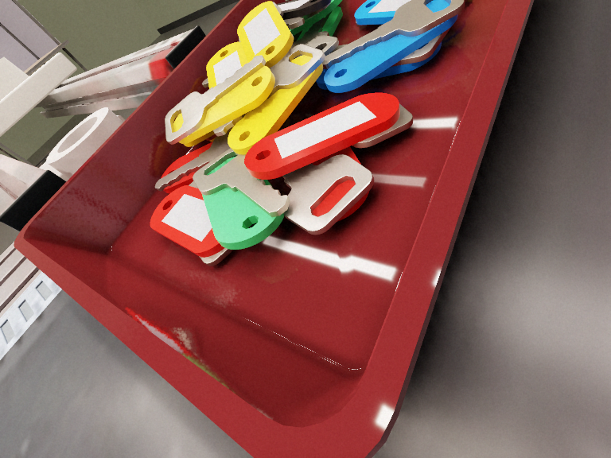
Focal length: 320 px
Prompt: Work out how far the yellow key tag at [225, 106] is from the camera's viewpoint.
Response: around 12.2 cm

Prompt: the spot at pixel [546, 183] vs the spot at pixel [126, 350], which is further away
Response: the spot at pixel [126, 350]

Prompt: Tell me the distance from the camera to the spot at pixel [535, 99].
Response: around 8.3 cm

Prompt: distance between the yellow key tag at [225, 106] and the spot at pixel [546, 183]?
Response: around 10.6 cm

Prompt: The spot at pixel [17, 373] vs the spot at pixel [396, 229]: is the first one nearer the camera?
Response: no

